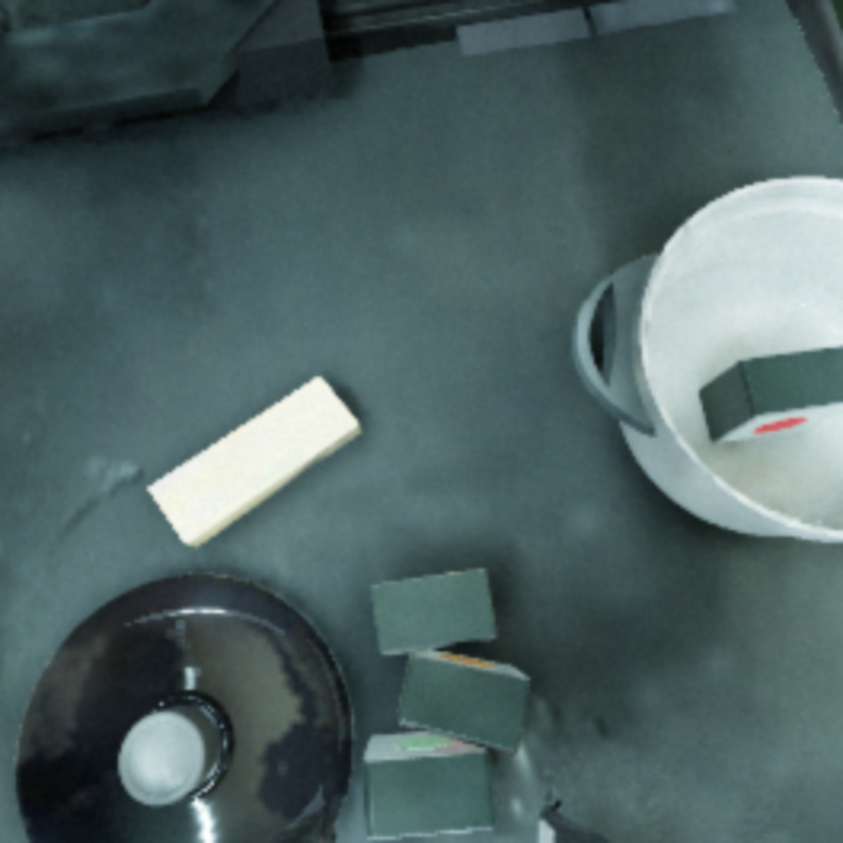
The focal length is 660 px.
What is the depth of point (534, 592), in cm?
24.0
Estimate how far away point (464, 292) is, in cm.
26.9
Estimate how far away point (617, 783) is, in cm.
22.4
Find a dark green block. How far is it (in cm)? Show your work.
Position in the image: (423, 803)
Edge pixels: (364, 788), (491, 777)
Span in pixels = sqrt((491 - 364)^2 + (788 - 777)^2) = 127 px
True span: about 3.7 cm
Depth = focal length * true span / span in pixels = 660 * 3.7 / 127 = 19.2 cm
